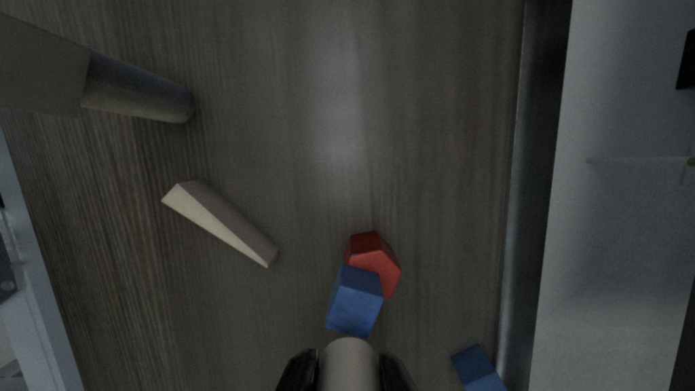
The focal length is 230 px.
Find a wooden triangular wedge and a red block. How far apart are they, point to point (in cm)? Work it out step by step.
Wooden triangular wedge: pixel (246, 235), depth ≈ 18.0 cm
Red block: pixel (369, 243), depth ≈ 17.3 cm
Gap in the image plane ≈ 9.6 cm
Depth gap = 18.0 - 17.3 = 0.7 cm
Distance = √(gap in the image plane² + depth gap²) = √(9.6² + 0.7²) = 9.6 cm
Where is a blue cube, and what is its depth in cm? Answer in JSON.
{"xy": [346, 311], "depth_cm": 13.6}
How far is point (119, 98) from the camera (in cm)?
12.3
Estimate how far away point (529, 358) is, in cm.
21.2
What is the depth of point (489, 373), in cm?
19.1
